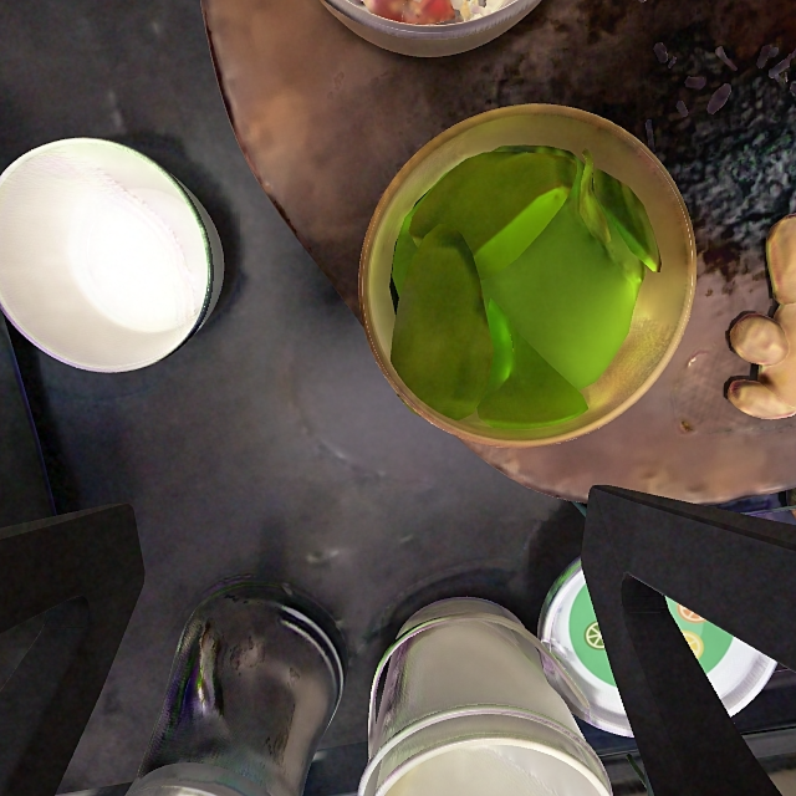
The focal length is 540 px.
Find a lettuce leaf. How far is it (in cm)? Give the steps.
Location: (454, 323)
Endpoints: (432, 409), (461, 233)
Size in the image = sqrt((461 - 432)^2 + (409 - 233)^2) = 178 px
Real size ≈ 6.2 cm
Depth = focal length * real size / size in the image = 540 * 6.2 / 178 = 18.8 cm
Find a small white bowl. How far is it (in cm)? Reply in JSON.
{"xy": [80, 212], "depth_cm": 29.8}
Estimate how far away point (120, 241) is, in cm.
31.0
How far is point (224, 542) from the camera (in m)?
0.366
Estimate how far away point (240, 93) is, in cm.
22.3
